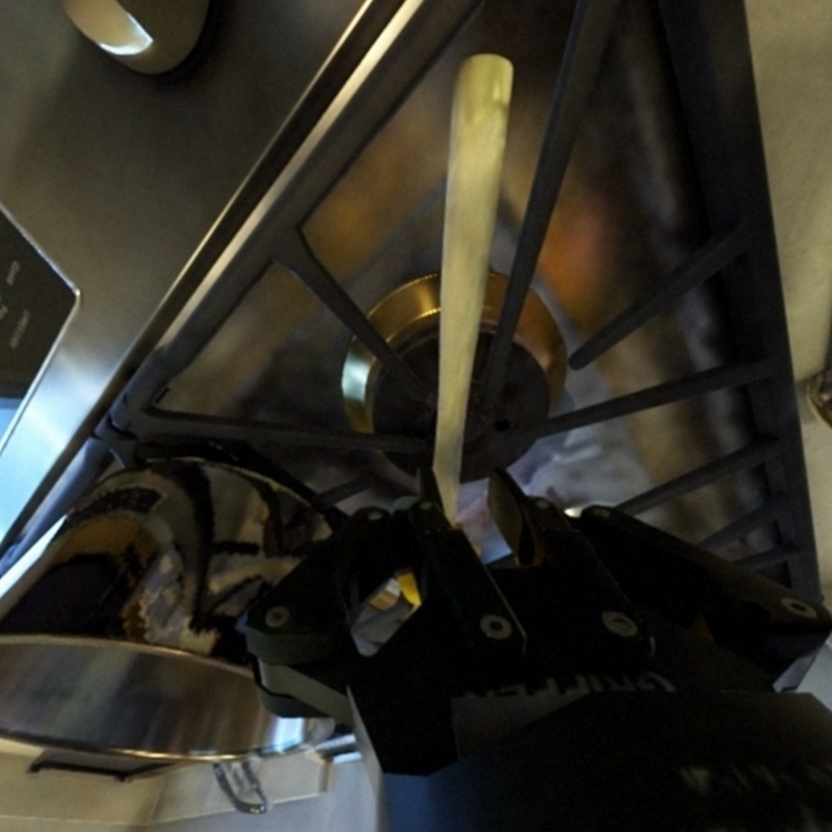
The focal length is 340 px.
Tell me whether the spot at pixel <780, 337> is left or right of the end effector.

Right.

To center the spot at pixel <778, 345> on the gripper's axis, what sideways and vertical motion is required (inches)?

Right by 5.6 inches, then up by 2.6 inches.

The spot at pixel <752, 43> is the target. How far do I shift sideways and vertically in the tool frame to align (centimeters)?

Right by 10.1 centimeters, then up by 17.2 centimeters.

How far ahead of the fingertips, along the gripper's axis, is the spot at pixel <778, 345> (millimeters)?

7 millimeters.

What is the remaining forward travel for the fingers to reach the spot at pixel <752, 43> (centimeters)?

1.8 centimeters.

